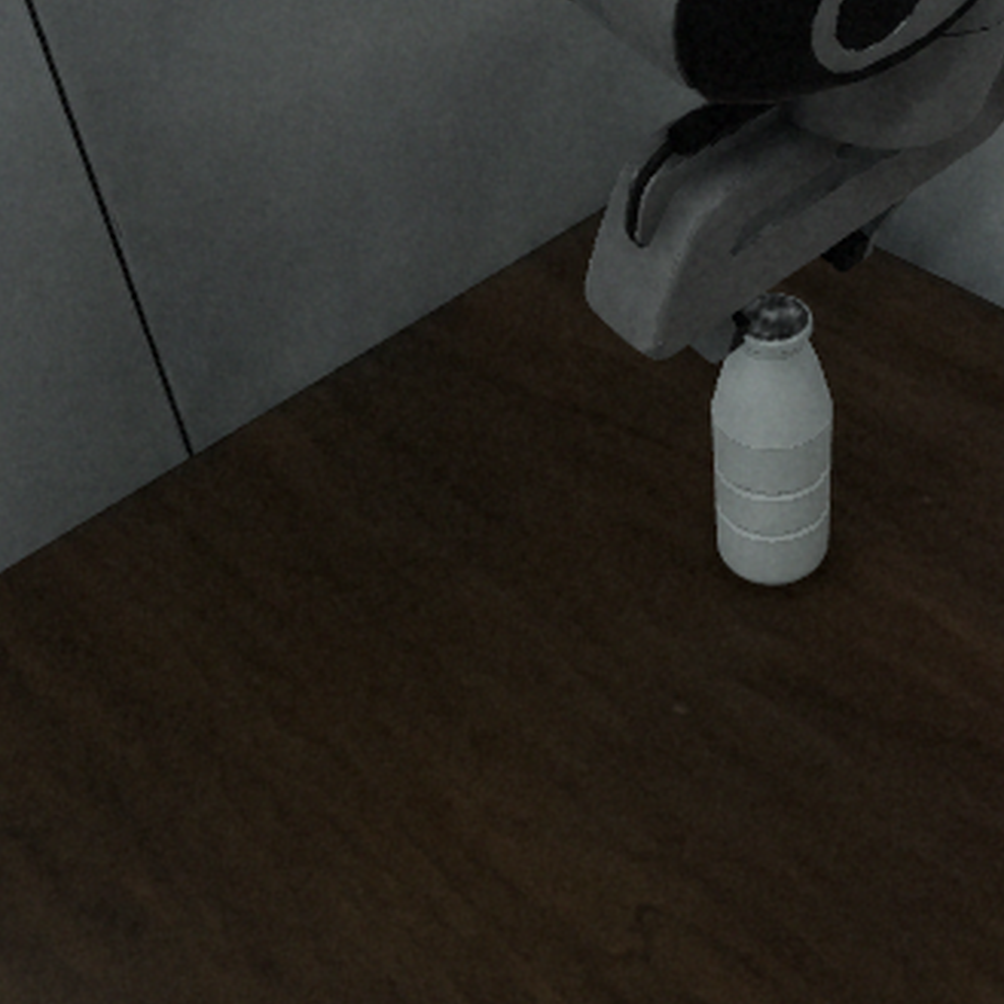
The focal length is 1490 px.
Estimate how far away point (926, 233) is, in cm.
95.2
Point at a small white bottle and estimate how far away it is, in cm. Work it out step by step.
Pixel: (761, 517)
Opposite edges: (714, 439), (829, 439)
Apparent span = 829 - 714 = 115 px
Physical span ≈ 4.8 cm
Depth = focal length × physical span / apparent span = 1490 × 4.8 / 115 = 62.2 cm
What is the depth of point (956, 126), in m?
0.472
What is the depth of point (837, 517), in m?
0.699
